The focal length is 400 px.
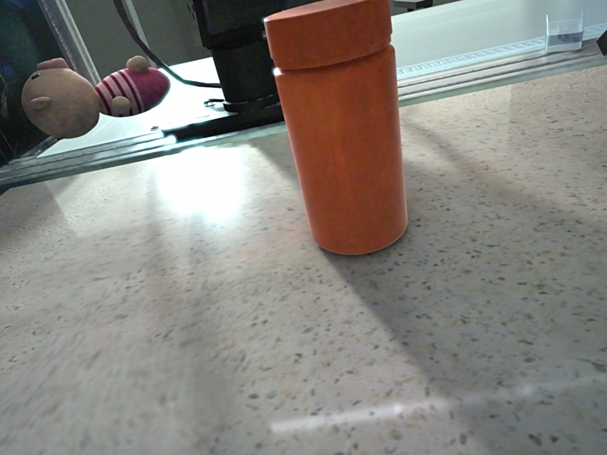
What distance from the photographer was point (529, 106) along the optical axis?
1.024 feet

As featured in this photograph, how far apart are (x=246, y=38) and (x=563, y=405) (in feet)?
1.22

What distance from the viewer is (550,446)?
0.11 meters

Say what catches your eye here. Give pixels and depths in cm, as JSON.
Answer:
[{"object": "translucent plastic container", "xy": [556, 31], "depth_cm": 41.3}, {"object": "orange cylindrical pill container", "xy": [338, 131], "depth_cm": 16.3}]

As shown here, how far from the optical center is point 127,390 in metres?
0.16

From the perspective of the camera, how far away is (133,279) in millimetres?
221

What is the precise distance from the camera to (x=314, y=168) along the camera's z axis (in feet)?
0.58

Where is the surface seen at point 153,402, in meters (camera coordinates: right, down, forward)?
(-0.056, 0.065, 0.150)

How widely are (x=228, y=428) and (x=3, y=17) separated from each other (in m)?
0.64

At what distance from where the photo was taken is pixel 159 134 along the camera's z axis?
462 mm

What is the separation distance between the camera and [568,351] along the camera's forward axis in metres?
0.13

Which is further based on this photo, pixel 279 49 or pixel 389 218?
pixel 389 218

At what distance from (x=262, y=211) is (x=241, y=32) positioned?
21.3cm

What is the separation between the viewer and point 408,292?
0.17 m

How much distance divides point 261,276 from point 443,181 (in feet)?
0.41

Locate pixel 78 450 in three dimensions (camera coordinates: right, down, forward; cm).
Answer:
(-7.8, 7.7, 13.9)

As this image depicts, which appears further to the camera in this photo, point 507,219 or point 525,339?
point 507,219

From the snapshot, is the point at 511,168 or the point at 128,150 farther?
the point at 128,150
